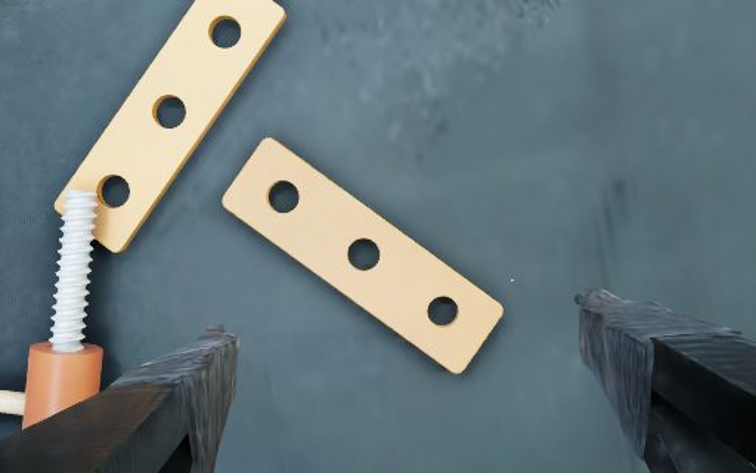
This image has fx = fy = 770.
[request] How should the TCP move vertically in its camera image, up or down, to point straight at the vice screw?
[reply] Down, in its own frame.
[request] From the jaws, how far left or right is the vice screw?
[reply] Just about 108 millimetres to the left.
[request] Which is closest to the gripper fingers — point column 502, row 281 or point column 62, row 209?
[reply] It's point column 502, row 281 that's closer.
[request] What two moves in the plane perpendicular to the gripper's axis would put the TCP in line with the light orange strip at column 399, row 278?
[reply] It's 7 millimetres to the right and 66 millimetres down in the gripper's frame.
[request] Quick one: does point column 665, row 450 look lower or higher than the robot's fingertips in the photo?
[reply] Point column 665, row 450 is lower in the photo.
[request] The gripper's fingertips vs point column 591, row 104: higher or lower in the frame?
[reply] In the frame, the gripper's fingertips appear lower than point column 591, row 104.
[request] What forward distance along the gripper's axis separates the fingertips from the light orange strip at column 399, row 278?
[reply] 117 millimetres in the pointing direction.
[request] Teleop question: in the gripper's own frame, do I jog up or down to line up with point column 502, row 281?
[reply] To aim directly at point column 502, row 281, the end effector must shift, in its own frame, down.
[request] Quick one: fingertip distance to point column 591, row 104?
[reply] Estimated at 171 millimetres.
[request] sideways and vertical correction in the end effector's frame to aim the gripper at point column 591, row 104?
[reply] In the end effector's frame, pointing the fingers straight at point column 591, row 104 calls for a shift of 80 millimetres to the right and 13 millimetres down.
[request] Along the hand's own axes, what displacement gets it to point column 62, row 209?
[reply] In the tool frame, the offset from the fingertips to point column 62, row 209 is 117 millimetres to the left, 45 millimetres down and 136 millimetres forward.
